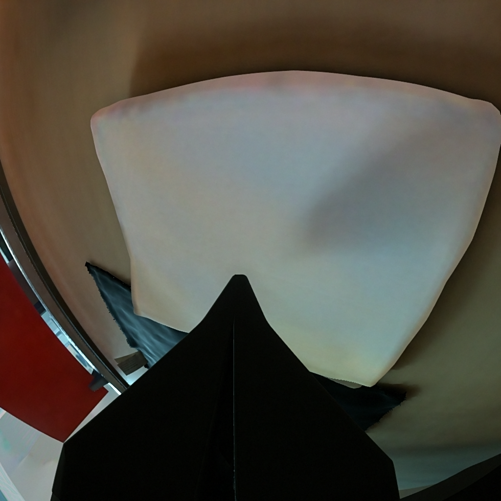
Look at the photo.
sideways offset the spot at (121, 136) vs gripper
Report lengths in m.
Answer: 0.051 m left
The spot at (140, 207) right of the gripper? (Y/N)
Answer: N
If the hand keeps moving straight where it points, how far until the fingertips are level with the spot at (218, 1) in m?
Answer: around 0.032 m
